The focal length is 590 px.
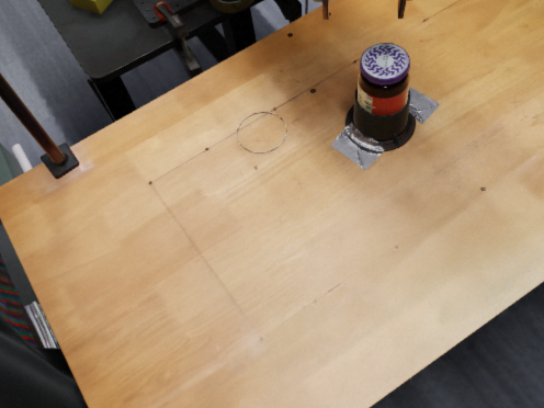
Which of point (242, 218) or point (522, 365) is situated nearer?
point (242, 218)

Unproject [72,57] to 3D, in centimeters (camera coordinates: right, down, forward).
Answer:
(-76.7, -56.4, 227.5)

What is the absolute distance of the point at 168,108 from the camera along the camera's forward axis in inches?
38.14

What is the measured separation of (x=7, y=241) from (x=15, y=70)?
75.1 centimetres

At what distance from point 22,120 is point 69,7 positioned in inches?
16.33

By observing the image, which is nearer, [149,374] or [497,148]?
[149,374]

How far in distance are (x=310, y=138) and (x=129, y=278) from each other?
34.1 cm

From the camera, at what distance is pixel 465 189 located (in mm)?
831

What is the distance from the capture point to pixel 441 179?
844mm

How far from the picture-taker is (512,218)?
0.801 meters

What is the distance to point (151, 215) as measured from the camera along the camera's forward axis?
2.856ft

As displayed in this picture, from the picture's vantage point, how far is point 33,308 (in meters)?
1.692

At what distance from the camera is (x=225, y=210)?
0.860 meters

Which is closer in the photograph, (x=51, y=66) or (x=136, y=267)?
(x=136, y=267)

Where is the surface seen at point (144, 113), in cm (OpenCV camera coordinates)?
(-21.0, -14.9, 96.9)

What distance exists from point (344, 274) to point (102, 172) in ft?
1.354

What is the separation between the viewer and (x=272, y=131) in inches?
36.26
